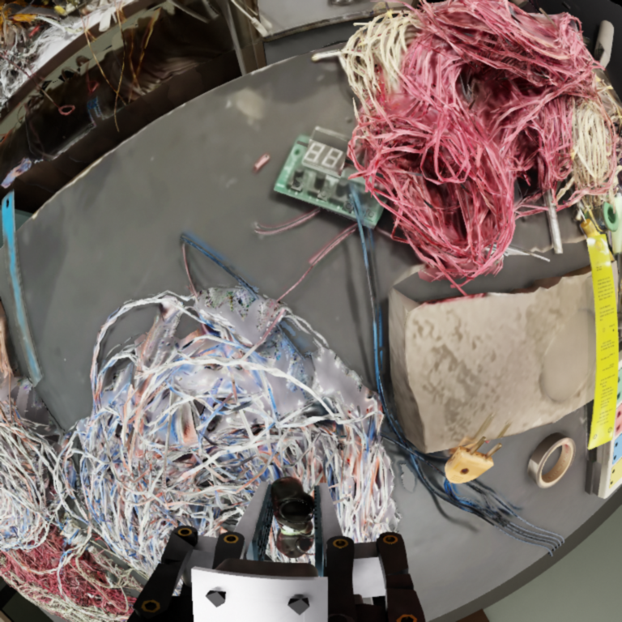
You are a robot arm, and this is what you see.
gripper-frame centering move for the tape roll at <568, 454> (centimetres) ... 29 to the right / 4 down
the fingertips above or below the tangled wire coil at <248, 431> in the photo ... below
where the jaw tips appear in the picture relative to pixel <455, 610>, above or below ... above
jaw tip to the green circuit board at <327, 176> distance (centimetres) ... 22
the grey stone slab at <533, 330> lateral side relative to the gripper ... right
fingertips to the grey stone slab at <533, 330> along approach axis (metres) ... 0.03
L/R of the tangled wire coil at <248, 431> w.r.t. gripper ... left
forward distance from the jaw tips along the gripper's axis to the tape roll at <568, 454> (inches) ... 3
